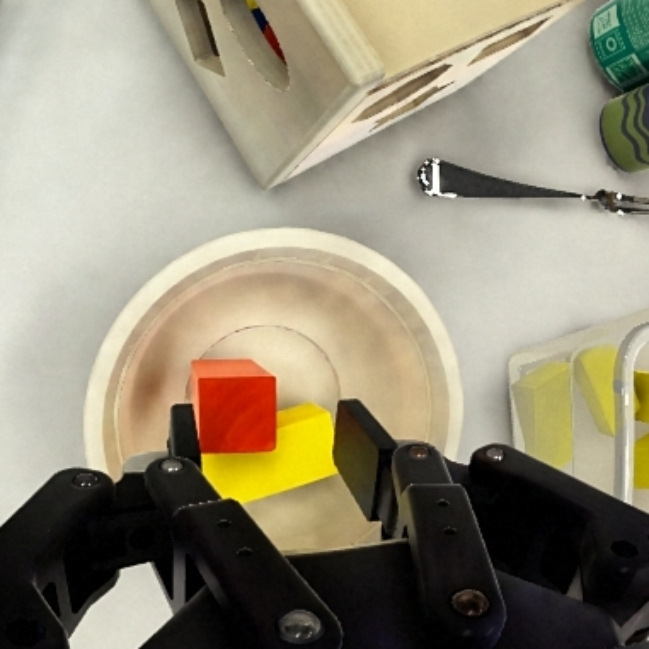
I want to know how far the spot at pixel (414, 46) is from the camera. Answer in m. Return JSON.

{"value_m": 0.147}

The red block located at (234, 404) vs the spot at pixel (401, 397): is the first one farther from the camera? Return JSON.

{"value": false}

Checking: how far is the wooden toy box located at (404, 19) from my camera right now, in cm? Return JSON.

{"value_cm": 14.6}

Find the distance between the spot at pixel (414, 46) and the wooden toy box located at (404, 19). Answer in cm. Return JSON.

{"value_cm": 0.9}

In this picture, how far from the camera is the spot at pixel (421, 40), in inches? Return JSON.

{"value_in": 5.8}

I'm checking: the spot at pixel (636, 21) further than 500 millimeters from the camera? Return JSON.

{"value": false}

